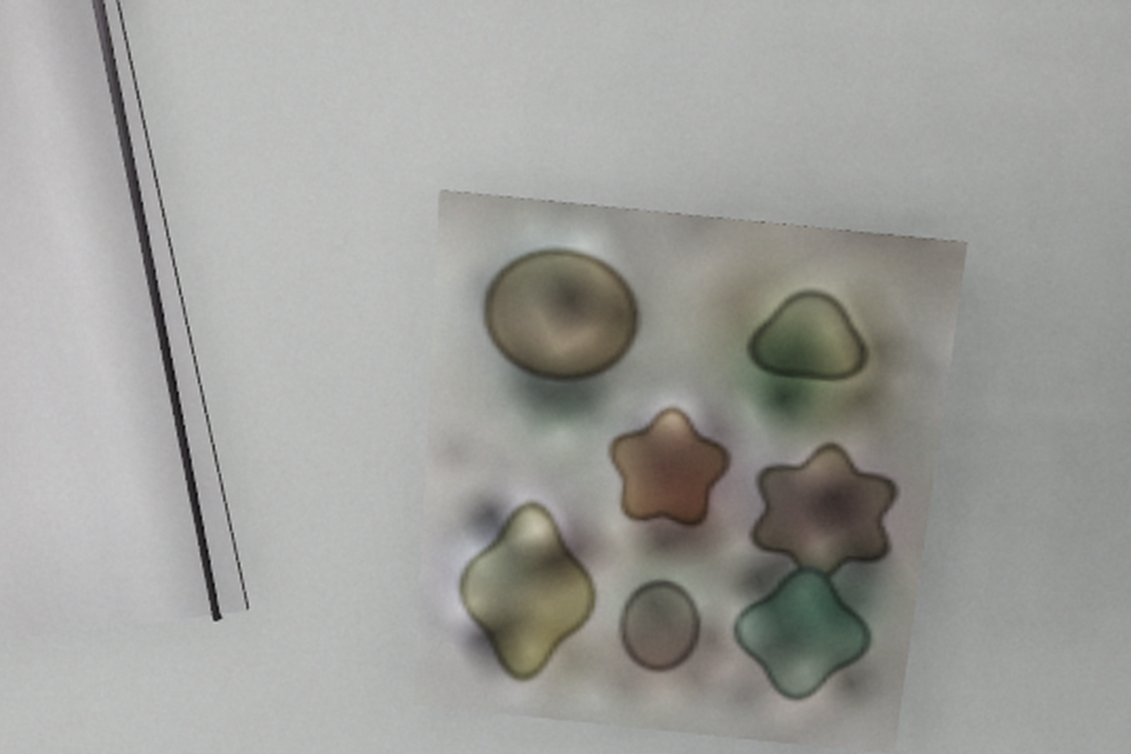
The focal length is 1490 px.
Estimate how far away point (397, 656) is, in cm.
22.2
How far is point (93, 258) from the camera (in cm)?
20.5
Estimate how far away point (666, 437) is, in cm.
20.9
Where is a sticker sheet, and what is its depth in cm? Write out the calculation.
Position in the image: (668, 455)
Edge pixels: (652, 728), (703, 217)
Apparent size = sqrt((703 - 652)^2 + (728 - 217)^2) = 514 px
Actual size: about 7.5 cm
Distance from the camera = focal length * actual size / apparent size = 1490 * 7.5 / 514 = 21.7 cm
